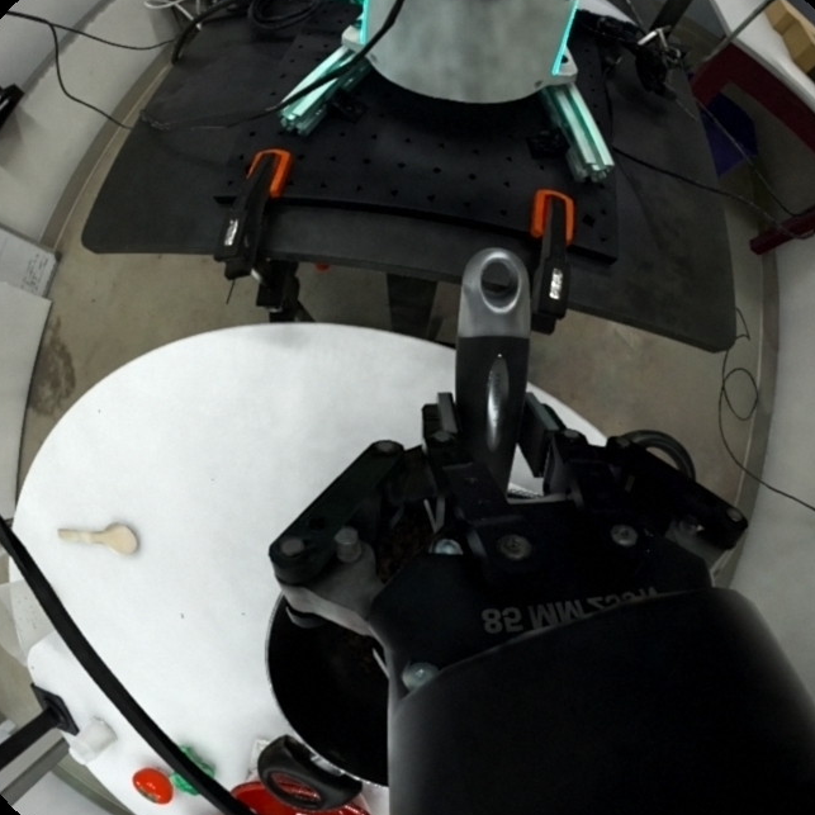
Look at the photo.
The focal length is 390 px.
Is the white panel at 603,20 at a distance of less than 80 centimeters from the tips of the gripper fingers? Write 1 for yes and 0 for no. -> 1
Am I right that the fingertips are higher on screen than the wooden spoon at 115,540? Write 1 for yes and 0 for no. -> 1
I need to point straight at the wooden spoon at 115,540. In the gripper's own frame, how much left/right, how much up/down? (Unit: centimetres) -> left by 32.0 and down by 16.7
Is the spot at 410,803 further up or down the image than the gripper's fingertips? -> down
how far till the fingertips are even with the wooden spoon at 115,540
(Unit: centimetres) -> 5.5
